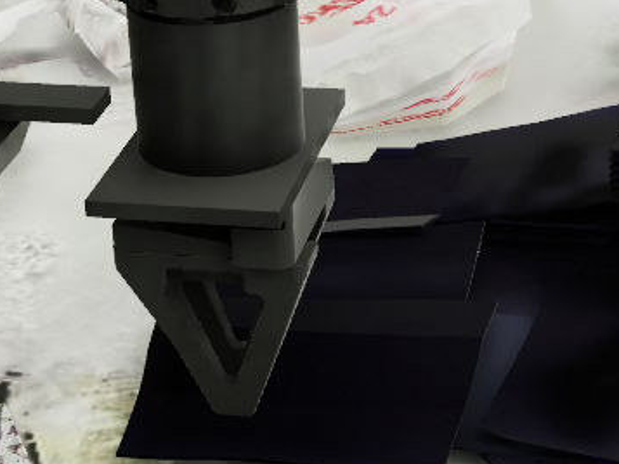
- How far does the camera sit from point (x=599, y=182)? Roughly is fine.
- 92 cm.
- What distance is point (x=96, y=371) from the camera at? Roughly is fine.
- 82 cm.
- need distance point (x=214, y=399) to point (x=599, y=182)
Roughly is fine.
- 27 cm.
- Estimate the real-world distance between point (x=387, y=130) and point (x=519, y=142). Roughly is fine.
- 8 cm.
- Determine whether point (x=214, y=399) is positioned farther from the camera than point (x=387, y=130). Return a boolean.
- False
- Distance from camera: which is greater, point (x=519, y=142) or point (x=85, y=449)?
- Point (x=519, y=142).
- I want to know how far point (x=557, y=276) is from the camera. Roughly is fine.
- 85 cm.
